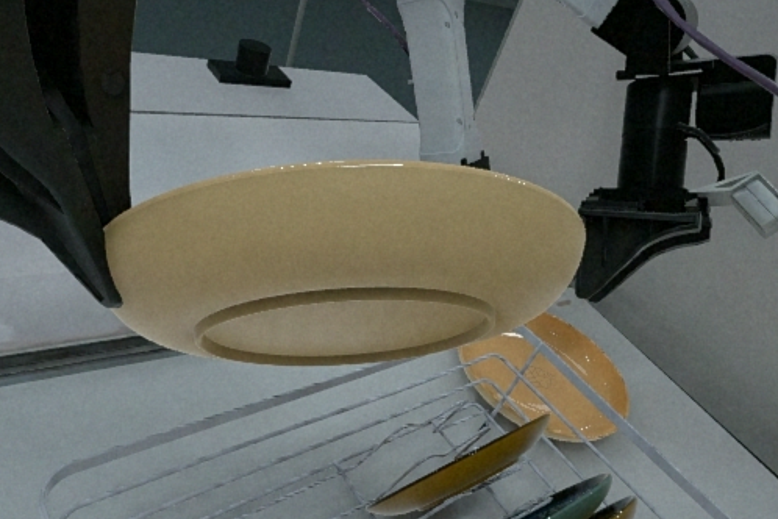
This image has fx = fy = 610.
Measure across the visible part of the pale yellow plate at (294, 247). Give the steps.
Real size ≈ 15.8 cm
Edges: (114, 280), (584, 244)
Size in the image = √((584 − 114)² + (280 − 244)²) = 471 px
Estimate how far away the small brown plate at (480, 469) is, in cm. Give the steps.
Real size ≈ 12.2 cm
Edges: (384, 514), (543, 432)
Size in the image = √((543 − 384)² + (514 − 432)²) = 179 px
Distance from the camera = focal length × real size / size in the image = 610 × 12.2 / 179 = 41.6 cm
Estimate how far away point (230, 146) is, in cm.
89.1
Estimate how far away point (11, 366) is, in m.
0.509
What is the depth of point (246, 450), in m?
0.496
